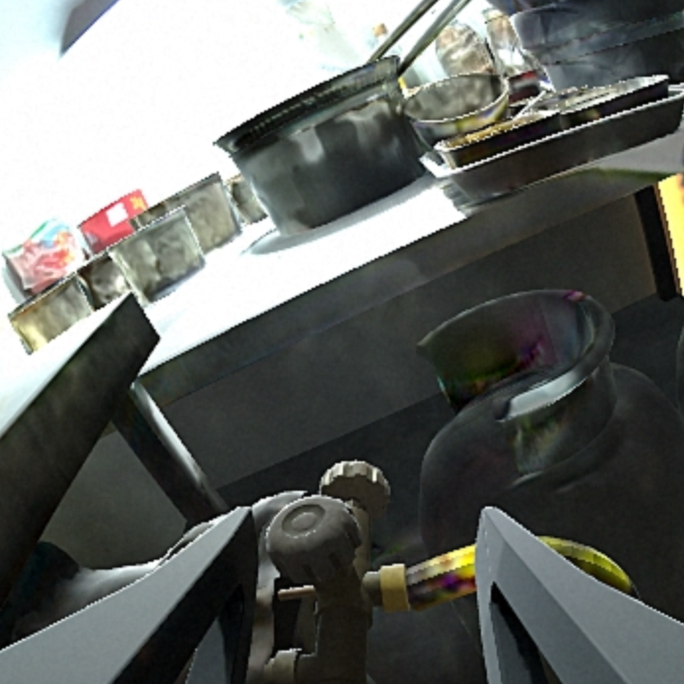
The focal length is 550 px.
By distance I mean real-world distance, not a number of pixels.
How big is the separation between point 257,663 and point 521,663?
0.100 metres

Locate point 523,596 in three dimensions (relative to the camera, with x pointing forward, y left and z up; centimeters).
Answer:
(6.8, -2.5, -3.6)

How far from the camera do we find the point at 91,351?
0.311m

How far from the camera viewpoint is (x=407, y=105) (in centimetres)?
64.1

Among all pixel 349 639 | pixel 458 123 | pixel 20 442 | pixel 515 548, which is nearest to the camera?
pixel 515 548

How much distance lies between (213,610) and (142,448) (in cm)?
35.3

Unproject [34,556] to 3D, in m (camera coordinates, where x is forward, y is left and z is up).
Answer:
(0.210, 0.142, -0.096)

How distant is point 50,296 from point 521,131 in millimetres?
694

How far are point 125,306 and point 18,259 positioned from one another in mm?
854

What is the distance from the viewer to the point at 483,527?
0.094 m

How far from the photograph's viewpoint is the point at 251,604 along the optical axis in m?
0.092

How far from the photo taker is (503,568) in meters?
0.078

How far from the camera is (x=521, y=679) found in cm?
7.4

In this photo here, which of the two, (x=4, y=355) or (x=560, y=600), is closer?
(x=560, y=600)

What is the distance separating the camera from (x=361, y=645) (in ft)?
0.477

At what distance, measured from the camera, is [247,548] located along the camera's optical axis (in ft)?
0.304

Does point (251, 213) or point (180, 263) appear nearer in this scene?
point (180, 263)

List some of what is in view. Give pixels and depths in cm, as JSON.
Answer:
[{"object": "round metal bowl", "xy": [430, 113], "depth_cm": 67.0}, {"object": "metal tray", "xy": [647, 121], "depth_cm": 37.2}, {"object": "utensil", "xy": [440, 20], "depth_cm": 58.2}, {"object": "gas hose", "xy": [450, 572], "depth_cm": 16.3}, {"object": "dark grey pot", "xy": [357, 127], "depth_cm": 59.0}]
